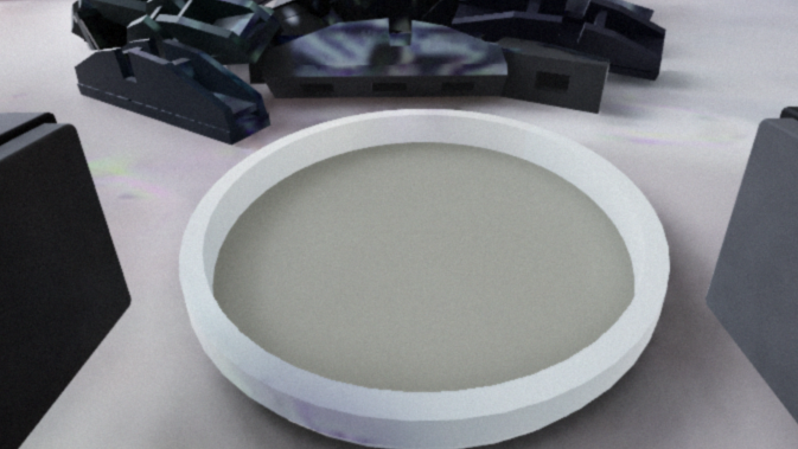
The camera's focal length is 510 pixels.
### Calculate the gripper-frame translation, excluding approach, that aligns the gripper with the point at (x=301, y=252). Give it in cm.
2.2cm left; 2.2cm down.

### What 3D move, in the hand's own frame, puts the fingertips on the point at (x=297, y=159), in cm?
2.9cm left; 1.6cm down; 5.5cm forward.

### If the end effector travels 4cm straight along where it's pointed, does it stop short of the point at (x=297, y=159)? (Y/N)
Y.

